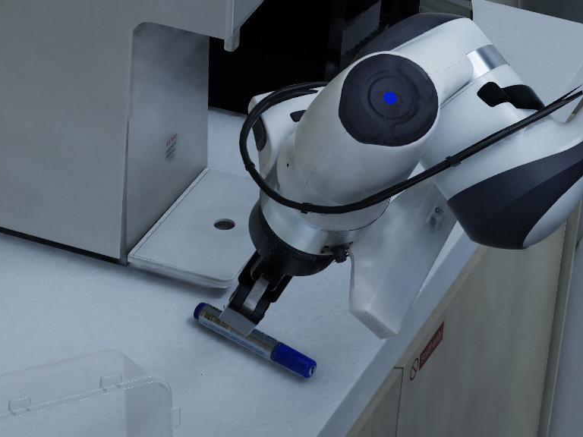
<question>Taking depth into account, what's the distance between the marker located at (258, 344) and the light grey slab located at (197, 284)? Roughly is fine. Use a full sentence.</question>
<answer>The estimated distance from the light grey slab located at (197, 284) to the marker located at (258, 344) is 0.1 meters.</answer>
<question>The spot at pixel (153, 149) to the light grey plate located at (192, 240), how far? Roughly is fine. Use a full sentence.</question>
<answer>The estimated distance from the light grey plate located at (192, 240) to the spot at pixel (153, 149) is 0.1 meters.</answer>
<question>Estimate the camera's range to the light grey plate located at (192, 240). Roughly is fine. Use a full sentence.</question>
<answer>From the lens, the light grey plate located at (192, 240) is about 2.5 meters away.</answer>
